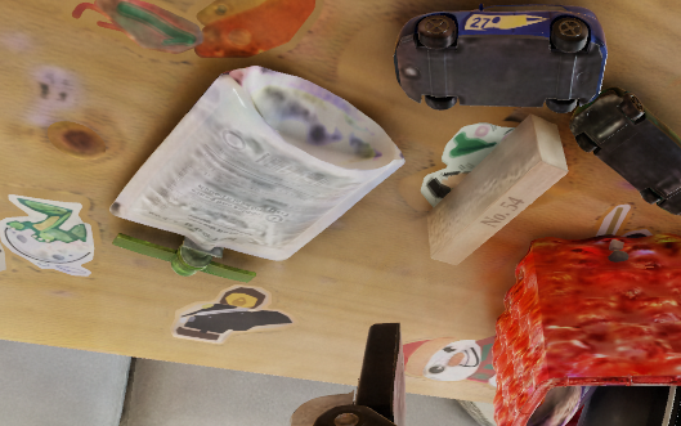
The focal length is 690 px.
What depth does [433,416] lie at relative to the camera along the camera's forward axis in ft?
4.918

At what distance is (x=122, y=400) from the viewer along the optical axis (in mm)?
1232

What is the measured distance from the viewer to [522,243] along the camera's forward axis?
13.36 inches

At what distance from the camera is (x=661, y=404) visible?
287mm

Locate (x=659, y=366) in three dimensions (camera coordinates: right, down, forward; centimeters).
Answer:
(14.0, 6.7, 28.3)

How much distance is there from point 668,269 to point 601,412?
0.254 ft

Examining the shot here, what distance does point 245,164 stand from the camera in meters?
0.256

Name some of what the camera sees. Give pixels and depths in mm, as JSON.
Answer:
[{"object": "blue toy car", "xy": [507, 43], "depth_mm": 207}, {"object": "wooden block", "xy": [524, 147], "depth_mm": 261}]

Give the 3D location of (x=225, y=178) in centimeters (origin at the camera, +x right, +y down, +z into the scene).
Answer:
(-4.2, -1.3, 27.0)

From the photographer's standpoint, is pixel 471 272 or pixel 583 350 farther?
pixel 471 272

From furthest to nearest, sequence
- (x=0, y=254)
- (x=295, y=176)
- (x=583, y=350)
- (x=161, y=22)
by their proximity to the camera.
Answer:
(x=0, y=254) > (x=583, y=350) > (x=295, y=176) > (x=161, y=22)

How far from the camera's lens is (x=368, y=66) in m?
0.248

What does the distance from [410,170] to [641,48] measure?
0.345 ft

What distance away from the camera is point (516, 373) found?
0.338 metres

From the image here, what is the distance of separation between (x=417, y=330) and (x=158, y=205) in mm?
184

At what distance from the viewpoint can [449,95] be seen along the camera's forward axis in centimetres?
23.0

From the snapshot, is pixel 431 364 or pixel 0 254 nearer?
pixel 0 254

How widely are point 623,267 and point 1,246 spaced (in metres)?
0.289
